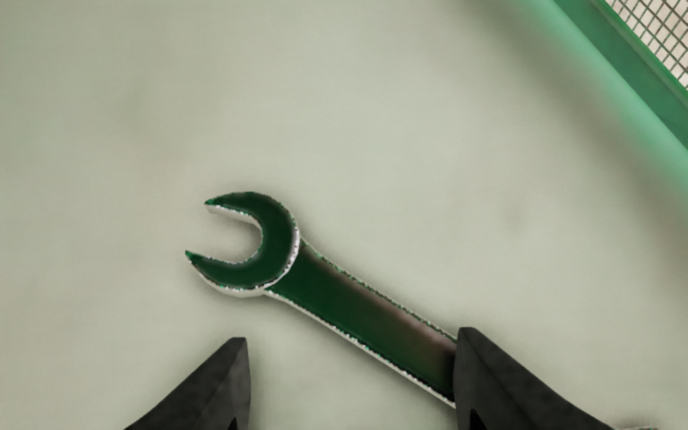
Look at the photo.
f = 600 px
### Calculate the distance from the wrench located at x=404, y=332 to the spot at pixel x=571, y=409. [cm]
4.8 cm

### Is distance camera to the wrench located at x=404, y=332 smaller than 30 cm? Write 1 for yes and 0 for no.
1

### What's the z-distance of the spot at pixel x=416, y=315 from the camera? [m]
0.122 m

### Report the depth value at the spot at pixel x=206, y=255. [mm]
129 mm

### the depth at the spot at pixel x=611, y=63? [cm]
15.0 cm

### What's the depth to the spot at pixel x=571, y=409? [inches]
3.0 in

